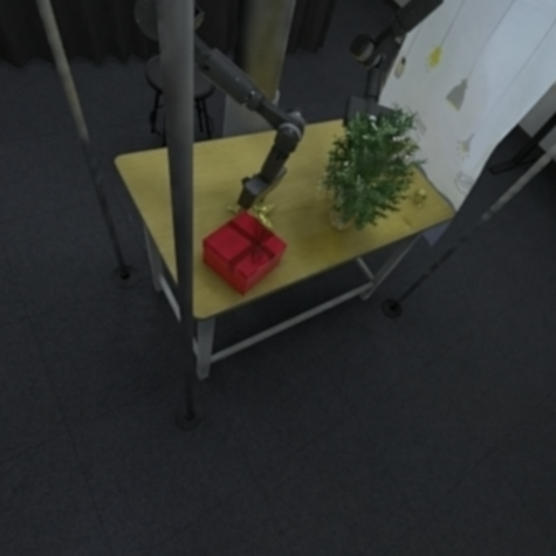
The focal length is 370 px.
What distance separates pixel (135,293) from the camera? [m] 1.74
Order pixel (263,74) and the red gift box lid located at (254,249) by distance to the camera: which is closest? red gift box lid located at (254,249)
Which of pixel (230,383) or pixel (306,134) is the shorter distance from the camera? pixel (306,134)
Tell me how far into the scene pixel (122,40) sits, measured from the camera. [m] 2.38
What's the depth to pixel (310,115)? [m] 2.68
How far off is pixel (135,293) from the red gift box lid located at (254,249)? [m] 1.00
